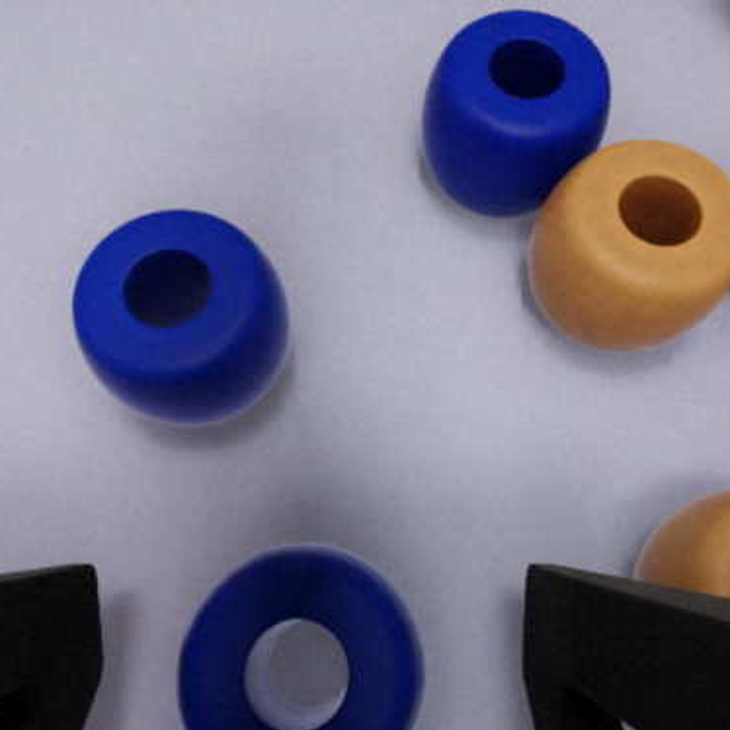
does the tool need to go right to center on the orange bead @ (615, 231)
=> yes
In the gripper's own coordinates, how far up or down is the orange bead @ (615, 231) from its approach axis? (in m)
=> up 0.045 meters
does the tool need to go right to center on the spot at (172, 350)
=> no
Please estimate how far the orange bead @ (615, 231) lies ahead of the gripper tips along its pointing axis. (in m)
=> 0.016 meters
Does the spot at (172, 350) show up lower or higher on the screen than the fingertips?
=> higher
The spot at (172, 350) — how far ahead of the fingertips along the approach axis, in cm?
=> 0.7 centimeters
